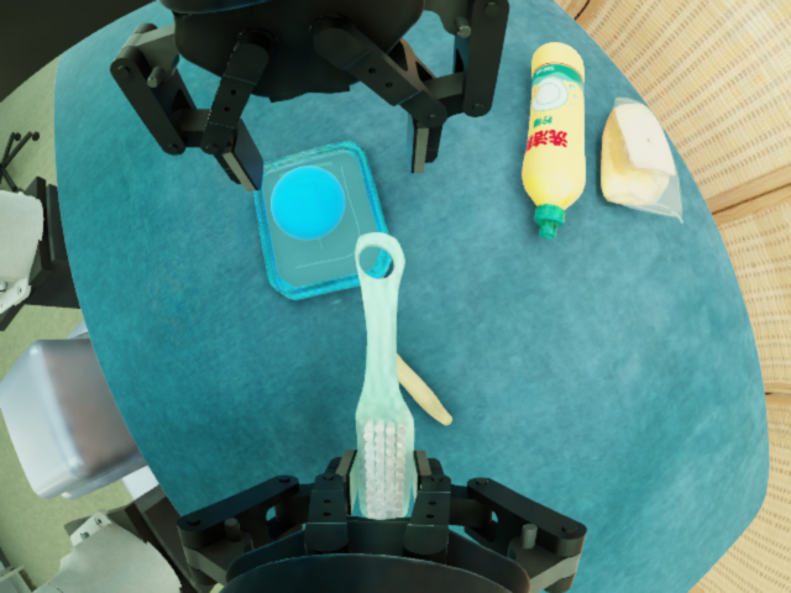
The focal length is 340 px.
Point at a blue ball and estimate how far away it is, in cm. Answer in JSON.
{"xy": [318, 190], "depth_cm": 24.2}
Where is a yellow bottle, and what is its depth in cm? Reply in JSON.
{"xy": [564, 66], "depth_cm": 26.1}
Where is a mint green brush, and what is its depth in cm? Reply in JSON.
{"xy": [380, 455], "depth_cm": 15.6}
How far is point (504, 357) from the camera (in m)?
0.297
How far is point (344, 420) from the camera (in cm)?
29.2
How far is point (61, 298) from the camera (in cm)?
38.7
